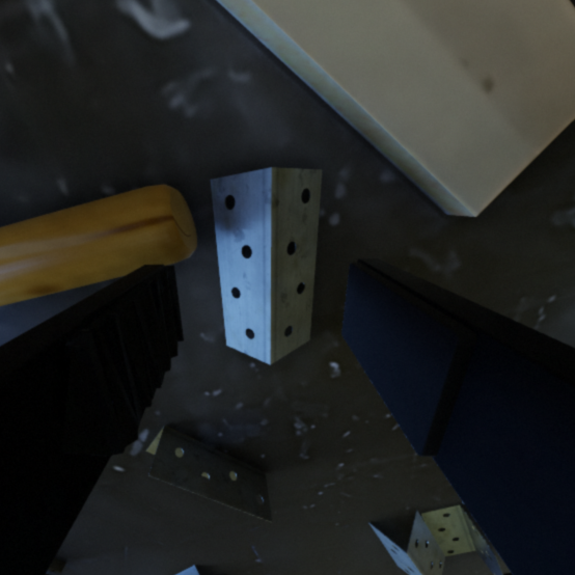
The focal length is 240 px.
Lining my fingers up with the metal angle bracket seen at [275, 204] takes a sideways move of 0.5 cm to the right.
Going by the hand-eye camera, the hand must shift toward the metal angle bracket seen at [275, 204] up.
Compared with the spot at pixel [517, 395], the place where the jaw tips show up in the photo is higher.
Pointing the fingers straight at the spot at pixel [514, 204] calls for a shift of 11.1 cm to the right and 3.1 cm up.
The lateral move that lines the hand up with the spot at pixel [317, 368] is 3.4 cm to the right.
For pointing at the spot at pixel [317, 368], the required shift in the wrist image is down.
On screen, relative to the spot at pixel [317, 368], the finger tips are higher.
